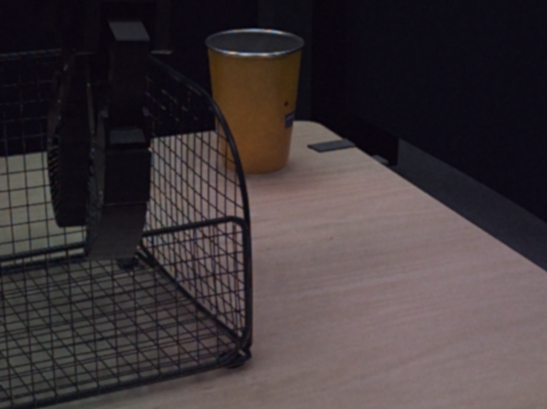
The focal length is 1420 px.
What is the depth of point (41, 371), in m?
0.86
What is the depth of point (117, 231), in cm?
76.8
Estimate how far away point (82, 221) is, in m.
0.83
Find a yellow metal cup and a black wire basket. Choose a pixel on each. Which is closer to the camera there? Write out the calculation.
Yellow metal cup: pixel (243, 78), depth ≈ 119.0 cm
Black wire basket: pixel (234, 358), depth ≈ 88.5 cm
Depths: 88.5 < 119.0
Closer to the camera: black wire basket
